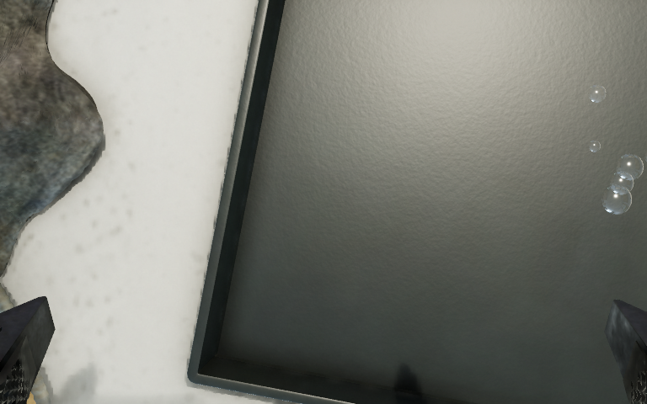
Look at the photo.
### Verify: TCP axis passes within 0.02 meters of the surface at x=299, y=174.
nope

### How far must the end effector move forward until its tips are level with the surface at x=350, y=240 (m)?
Still 0.096 meters.

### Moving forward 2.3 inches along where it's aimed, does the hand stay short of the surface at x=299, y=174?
yep

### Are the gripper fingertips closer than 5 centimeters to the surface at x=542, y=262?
nope

